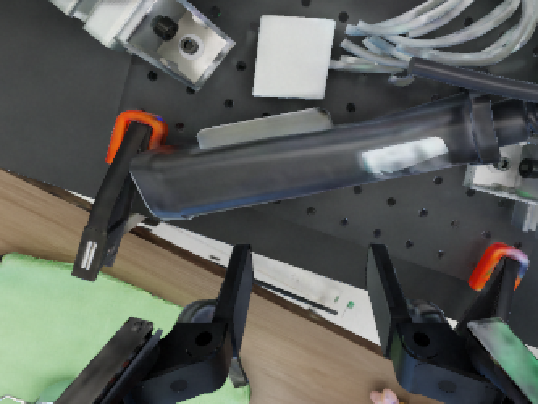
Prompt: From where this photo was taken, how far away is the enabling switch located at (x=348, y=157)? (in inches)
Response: 6.5

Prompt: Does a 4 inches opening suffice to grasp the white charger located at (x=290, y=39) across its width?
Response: Yes.

